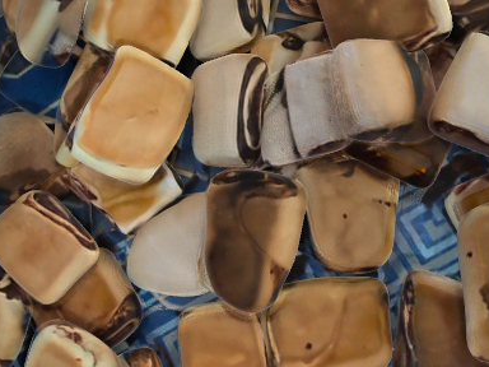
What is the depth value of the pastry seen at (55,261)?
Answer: Roughly 533 mm from the viewpoint.
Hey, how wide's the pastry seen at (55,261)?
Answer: Something like 106 mm.
